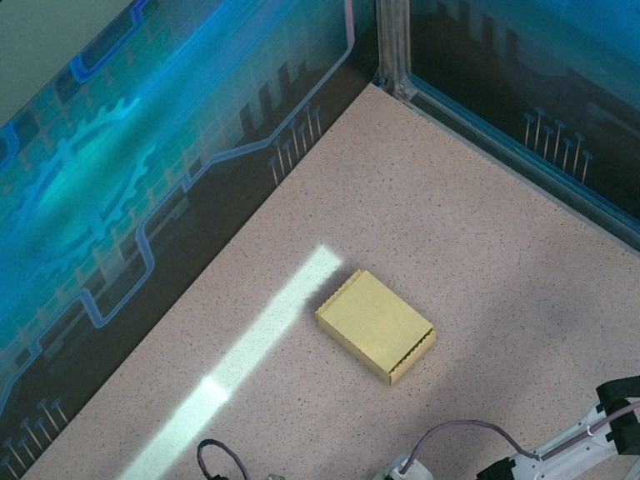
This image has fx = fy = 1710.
Q1. which is nearer, the surface at 459,92 or the surface at 549,7
A1. the surface at 549,7

Q2. Find the distance between the yellow cardboard box at 359,307 and the surface at 549,7.
A2. Straight line: 0.54m.

Q3. How far is the yellow cardboard box at 359,307 from me, looking through this camera?
A3. 2.58m, roughly.

Q4. Please tell me the depth of the surface at 162,397 as seen from the camera.
A4. Looks like 2.58m.

Q5. Please tell me the depth of the surface at 267,91 as seen from the camera.
A5. It's 2.48m away.

Q6. How far is the surface at 570,135 from where the picture was taken?
A6. Depth: 2.60m.

